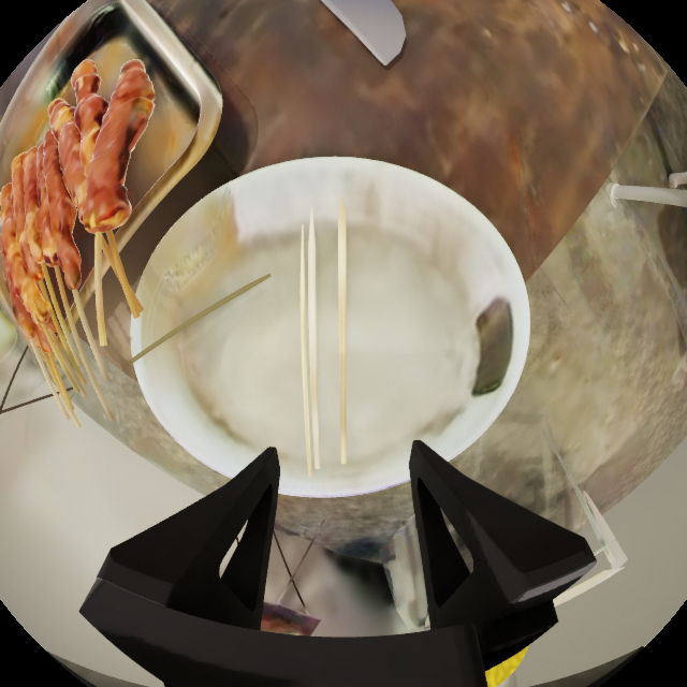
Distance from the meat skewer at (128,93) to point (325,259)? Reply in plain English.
I'd say 17.8 centimeters.
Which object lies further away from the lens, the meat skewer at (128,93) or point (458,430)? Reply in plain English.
Probably point (458,430).
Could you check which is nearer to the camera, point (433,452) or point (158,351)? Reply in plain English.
Point (433,452) is in front.
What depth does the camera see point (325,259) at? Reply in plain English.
Looks like 17.3 centimeters.
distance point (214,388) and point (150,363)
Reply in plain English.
5.6 centimeters or so.
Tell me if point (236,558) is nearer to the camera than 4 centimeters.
No.
